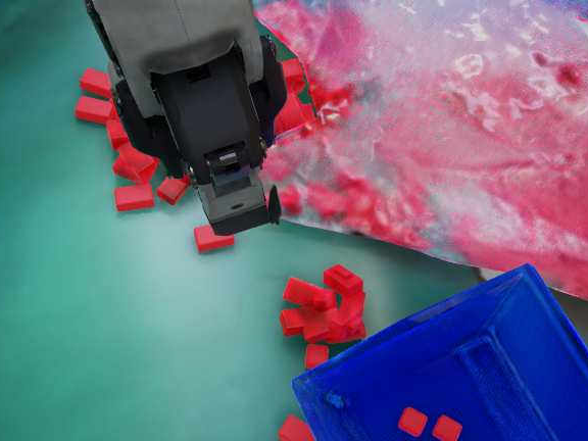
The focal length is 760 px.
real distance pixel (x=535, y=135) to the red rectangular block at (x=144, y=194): 22.0 cm
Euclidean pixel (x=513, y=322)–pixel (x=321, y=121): 15.0 cm
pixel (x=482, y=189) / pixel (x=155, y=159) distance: 18.7 cm
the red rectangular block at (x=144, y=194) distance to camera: 43.4 cm
